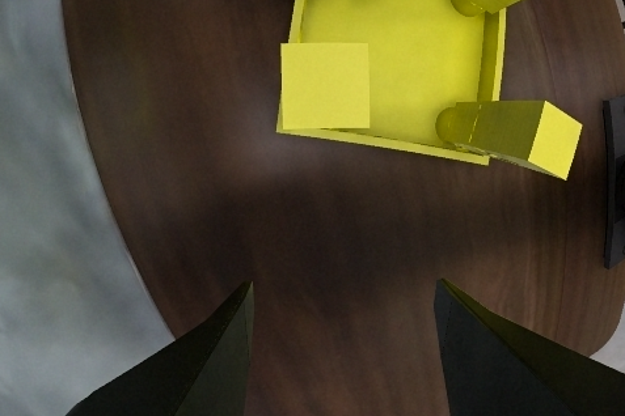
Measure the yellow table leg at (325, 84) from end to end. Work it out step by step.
Real span ≈ 3.0 cm
Edge pixels: (281, 86), (369, 84)
Span in the image = √((369 - 281)² + (86 - 84)²) = 88 px
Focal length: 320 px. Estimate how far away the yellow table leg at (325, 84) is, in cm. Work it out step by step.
Depth = focal length · real span / span in the image = 320 · 3.0 / 88 = 10.9 cm
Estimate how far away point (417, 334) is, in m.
0.29
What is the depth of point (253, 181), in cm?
25.3
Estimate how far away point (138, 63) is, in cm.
22.7
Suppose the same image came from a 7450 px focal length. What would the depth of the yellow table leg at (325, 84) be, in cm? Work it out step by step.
Depth = focal length · real span / span in the image = 7450 · 3.0 / 88 = 254.0 cm
